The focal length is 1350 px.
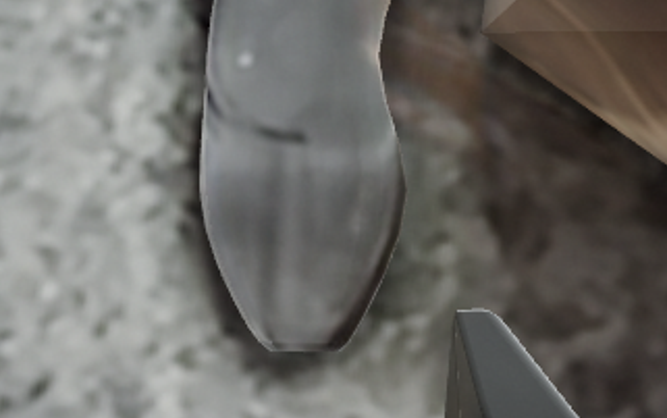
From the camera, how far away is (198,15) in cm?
15.2

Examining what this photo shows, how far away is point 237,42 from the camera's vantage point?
138mm

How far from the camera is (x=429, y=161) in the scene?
6.04 inches

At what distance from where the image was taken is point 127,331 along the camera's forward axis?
0.491 feet

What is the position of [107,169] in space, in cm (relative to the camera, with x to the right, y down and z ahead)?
(-2.5, -0.4, 15.1)

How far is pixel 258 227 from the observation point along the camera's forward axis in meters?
0.14

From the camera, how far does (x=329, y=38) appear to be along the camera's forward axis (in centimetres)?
13.9

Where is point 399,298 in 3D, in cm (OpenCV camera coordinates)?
(0.7, 1.0, 15.2)

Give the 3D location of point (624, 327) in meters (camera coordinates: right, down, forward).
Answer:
(0.033, 0.013, 0.154)

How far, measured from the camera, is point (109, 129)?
0.15 m

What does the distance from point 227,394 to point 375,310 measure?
0.062 ft

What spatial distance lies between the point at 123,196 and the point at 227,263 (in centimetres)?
1.8

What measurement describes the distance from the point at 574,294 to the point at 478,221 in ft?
0.04

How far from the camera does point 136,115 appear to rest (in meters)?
0.15

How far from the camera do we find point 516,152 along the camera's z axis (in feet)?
0.51
